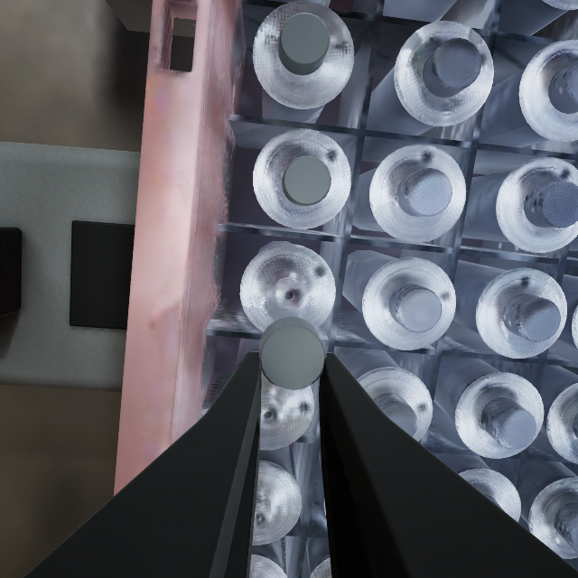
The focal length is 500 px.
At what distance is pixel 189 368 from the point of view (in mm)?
163

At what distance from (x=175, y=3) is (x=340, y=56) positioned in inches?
2.27

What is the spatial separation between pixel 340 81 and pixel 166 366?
0.342 ft

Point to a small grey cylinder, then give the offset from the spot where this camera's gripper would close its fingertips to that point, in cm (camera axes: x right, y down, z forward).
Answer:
(302,54), offset (0.3, -9.0, 2.8)

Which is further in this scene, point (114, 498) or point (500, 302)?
point (500, 302)

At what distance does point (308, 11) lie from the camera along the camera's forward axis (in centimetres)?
15.9

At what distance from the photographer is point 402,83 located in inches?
6.46

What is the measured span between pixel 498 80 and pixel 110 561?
24.2 centimetres

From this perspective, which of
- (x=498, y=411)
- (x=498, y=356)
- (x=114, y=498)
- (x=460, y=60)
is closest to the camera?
(x=114, y=498)

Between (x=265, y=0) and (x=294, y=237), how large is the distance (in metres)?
0.082

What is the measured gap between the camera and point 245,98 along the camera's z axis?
0.804ft

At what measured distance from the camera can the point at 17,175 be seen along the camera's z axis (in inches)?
36.51

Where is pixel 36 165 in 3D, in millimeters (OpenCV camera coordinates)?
(-463, -226, 926)

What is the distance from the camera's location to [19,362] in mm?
968

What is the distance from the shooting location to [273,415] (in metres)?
0.169

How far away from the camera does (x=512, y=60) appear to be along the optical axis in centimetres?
20.1

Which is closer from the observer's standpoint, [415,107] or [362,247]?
[415,107]

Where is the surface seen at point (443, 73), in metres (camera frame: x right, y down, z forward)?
(0.047, -0.066, 0.154)
